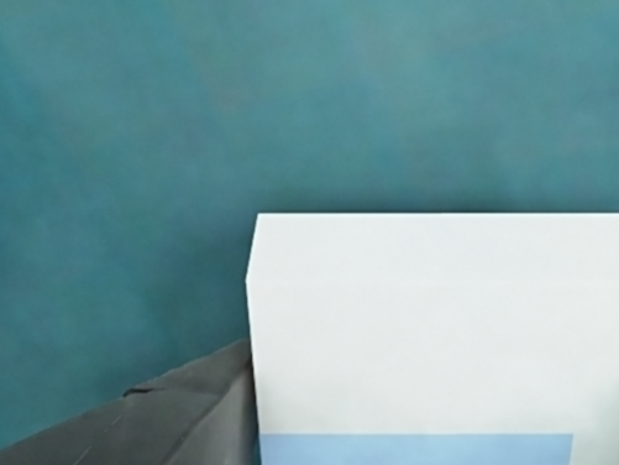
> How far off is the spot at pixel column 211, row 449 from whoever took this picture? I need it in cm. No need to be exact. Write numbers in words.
thirteen centimetres
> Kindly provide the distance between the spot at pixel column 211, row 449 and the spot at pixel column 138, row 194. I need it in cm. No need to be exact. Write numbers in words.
six centimetres
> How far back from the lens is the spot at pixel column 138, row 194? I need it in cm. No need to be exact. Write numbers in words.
seventeen centimetres
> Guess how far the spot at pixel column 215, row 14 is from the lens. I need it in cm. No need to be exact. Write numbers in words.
fifteen centimetres
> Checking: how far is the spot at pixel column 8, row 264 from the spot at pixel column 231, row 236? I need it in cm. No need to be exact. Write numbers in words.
four centimetres
